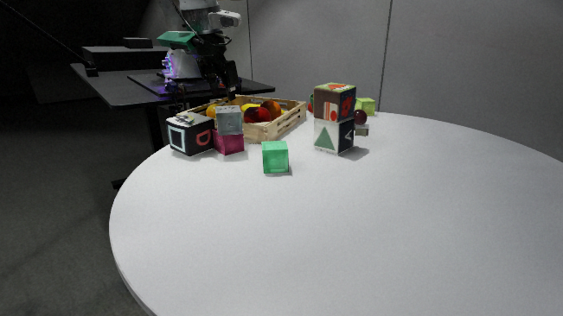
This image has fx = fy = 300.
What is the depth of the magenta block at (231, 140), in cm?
76.0
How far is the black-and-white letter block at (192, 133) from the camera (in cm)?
68.2
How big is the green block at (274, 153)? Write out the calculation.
Actual span ≈ 7.3 cm
Edge pixels: (274, 140), (276, 172)
Span in the image = √((276 − 274)² + (172 − 140)²) = 32 px
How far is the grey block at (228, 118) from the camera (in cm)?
71.8
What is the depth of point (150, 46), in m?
1.66
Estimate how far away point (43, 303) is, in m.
1.18
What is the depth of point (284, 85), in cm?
232.8
